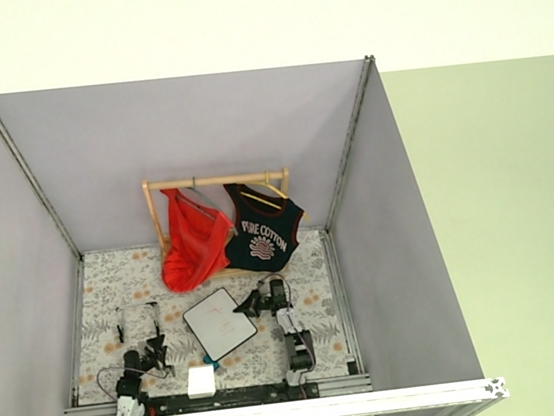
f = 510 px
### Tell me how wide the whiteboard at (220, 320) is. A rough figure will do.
Around 0.2 m across.

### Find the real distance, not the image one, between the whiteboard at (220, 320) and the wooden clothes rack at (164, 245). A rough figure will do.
They're about 0.4 m apart.

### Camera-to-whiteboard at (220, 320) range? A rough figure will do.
Around 2.0 m.

